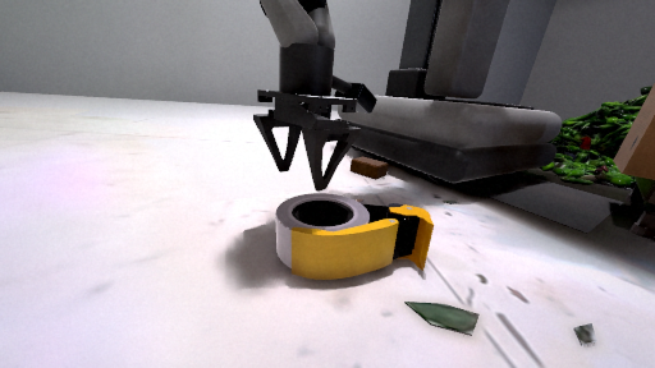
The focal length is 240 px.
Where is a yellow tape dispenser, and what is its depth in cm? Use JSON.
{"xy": [314, 240], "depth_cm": 23.2}
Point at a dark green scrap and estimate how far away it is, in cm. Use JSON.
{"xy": [462, 325], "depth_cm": 21.0}
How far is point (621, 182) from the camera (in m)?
0.678
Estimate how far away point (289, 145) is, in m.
0.321
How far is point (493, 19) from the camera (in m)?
0.601
